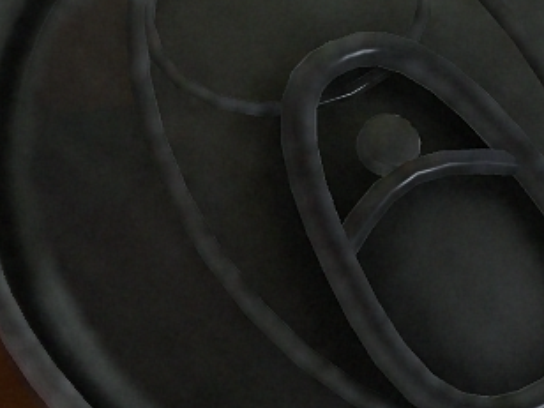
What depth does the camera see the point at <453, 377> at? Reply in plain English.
0.082 meters, roughly.

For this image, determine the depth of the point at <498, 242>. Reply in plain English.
That's 0.086 meters.

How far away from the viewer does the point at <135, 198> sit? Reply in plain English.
Roughly 0.082 meters.

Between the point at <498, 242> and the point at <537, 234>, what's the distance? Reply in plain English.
They're about 0.003 meters apart.

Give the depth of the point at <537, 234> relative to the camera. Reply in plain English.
Roughly 0.087 meters.

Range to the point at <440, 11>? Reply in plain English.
It's about 0.092 meters away.

